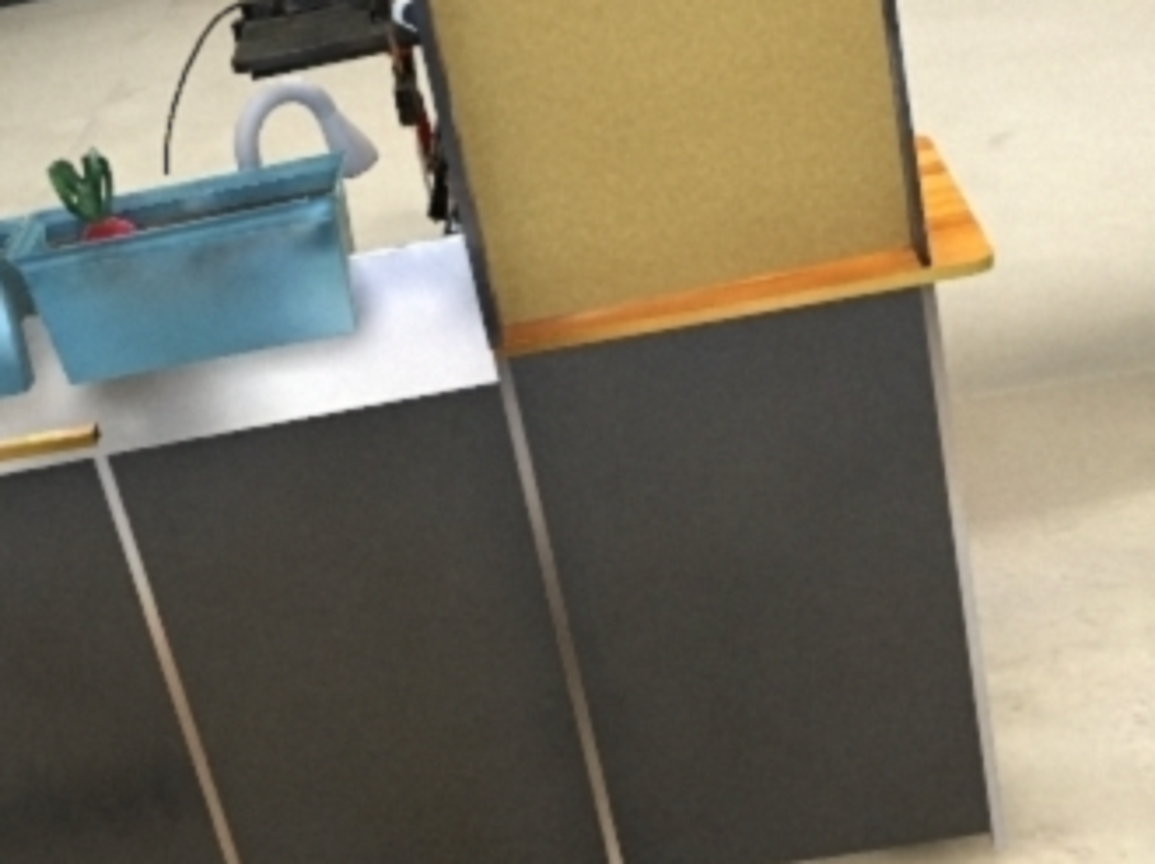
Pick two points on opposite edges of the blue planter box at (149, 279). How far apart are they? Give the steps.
Actual size ≈ 25.0 cm
Endpoints: (35, 303), (353, 239)
Apparent size = √((353 - 35)² + (303 - 239)²) = 324 px
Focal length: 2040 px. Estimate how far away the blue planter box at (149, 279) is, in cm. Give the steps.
Depth = focal length · actual size / apparent size = 2040 · 25.0 / 324 = 157.4 cm
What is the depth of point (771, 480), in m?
1.657
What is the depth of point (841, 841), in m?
1.809
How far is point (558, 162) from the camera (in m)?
1.580
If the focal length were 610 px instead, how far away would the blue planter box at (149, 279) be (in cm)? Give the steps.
Depth = focal length · actual size / apparent size = 610 · 25.0 / 324 = 47.1 cm
